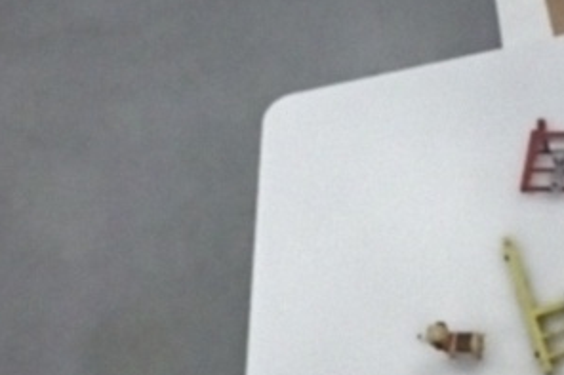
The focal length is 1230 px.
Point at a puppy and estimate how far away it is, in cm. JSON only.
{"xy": [454, 345], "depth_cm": 125.2}
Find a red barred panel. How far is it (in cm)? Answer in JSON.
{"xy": [559, 170], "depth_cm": 138.5}
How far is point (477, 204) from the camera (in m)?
1.399
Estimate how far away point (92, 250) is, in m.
2.644
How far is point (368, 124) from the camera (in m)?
1.526
